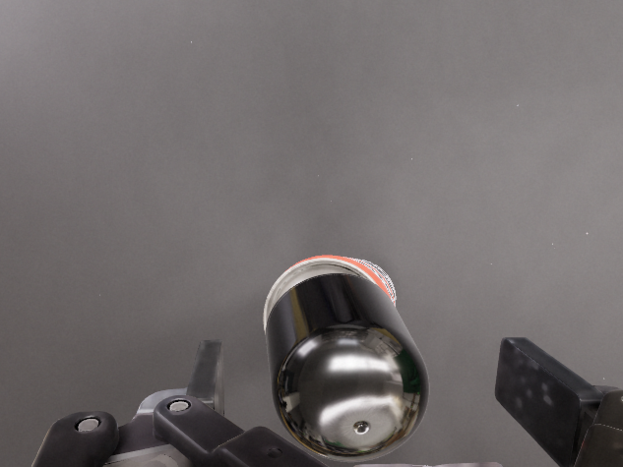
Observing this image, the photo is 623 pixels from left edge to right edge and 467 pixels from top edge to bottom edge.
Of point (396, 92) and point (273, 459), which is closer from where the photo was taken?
point (273, 459)

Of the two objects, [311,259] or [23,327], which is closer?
[311,259]

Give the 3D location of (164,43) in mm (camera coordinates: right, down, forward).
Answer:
(-113, -145, 369)

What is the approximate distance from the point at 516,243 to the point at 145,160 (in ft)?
0.87

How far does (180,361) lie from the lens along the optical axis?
1.150 ft

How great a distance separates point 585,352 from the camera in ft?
1.01

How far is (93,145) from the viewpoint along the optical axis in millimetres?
375

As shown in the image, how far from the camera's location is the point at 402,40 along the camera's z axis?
1.111 ft

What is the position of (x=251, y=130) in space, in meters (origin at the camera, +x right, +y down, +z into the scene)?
(-0.044, -0.074, 0.353)

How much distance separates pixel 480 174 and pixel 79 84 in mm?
311

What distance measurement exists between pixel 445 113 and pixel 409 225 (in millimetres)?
75

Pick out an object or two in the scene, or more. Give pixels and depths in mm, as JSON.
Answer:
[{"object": "black lid", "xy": [341, 342], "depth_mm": 146}]

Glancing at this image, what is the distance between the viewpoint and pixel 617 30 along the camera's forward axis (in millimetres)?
318

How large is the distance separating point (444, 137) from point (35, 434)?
15.36 inches

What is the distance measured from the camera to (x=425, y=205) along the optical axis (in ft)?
1.08

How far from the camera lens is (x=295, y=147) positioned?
346 millimetres

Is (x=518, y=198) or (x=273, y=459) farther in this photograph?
(x=518, y=198)

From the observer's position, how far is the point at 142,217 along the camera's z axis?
36.3cm
